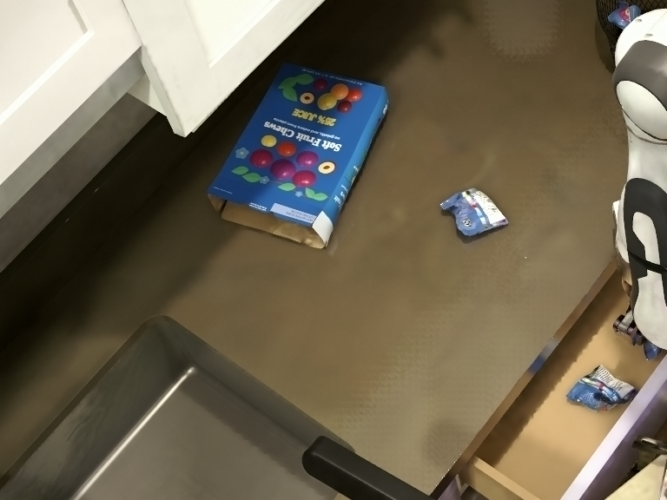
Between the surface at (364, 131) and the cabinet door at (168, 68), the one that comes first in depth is the cabinet door at (168, 68).
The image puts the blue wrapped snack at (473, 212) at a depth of 1.74 meters.
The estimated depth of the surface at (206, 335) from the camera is 1.74 meters.
